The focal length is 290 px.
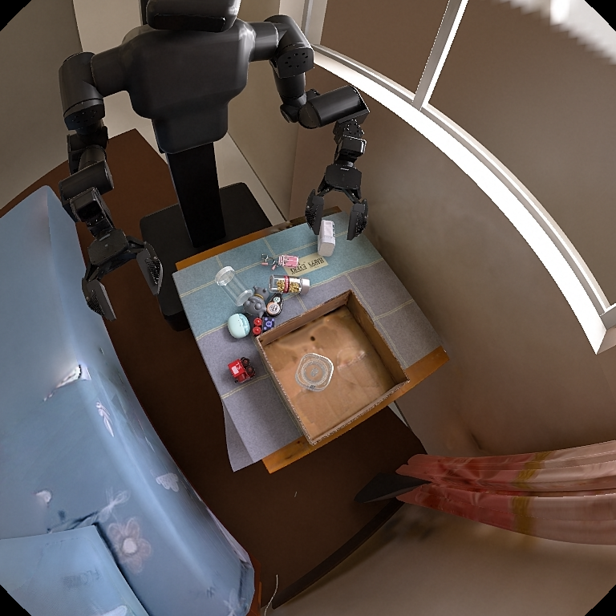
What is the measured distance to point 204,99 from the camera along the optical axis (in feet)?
1.505

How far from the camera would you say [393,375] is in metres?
0.628

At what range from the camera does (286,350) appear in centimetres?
63.5

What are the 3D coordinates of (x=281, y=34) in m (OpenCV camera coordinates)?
(-0.055, -0.578, 0.402)

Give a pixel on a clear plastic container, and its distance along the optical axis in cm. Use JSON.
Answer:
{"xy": [317, 376], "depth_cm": 58.0}

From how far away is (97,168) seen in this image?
43.5 cm

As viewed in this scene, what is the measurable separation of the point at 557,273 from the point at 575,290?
0.065 m

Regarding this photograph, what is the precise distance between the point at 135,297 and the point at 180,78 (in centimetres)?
112.4

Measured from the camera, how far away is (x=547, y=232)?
1.505 ft

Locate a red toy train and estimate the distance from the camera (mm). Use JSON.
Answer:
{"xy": [242, 371], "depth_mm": 586}

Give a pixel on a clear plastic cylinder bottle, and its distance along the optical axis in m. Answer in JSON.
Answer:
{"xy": [233, 283], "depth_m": 0.650}

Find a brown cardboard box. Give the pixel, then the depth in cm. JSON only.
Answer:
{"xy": [348, 396], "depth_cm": 60.4}

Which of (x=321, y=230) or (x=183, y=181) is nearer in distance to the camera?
(x=321, y=230)

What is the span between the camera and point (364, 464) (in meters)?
1.044

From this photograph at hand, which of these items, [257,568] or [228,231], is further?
[228,231]

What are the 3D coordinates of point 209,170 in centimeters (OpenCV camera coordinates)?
(-32.0, -44.8, 81.8)

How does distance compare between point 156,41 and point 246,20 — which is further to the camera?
point 246,20

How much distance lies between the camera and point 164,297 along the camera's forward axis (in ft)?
3.244

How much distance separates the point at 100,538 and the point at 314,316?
2.737 ft

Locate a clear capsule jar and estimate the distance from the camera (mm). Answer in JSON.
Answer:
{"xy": [290, 284], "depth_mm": 670}

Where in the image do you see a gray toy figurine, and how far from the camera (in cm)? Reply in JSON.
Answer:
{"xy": [255, 304], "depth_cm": 64.5}

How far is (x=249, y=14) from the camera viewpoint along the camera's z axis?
886 millimetres

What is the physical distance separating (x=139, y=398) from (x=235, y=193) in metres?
1.037
